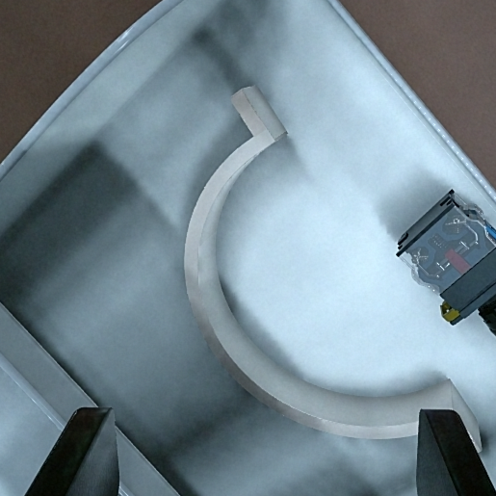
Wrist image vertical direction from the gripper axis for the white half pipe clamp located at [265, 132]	up
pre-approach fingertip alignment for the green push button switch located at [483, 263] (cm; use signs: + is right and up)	8.2, 0.1
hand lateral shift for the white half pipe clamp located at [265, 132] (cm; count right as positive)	-0.8
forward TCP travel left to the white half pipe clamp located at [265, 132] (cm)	13.0
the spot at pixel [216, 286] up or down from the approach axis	down
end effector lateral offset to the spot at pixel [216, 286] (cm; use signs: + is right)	-3.5
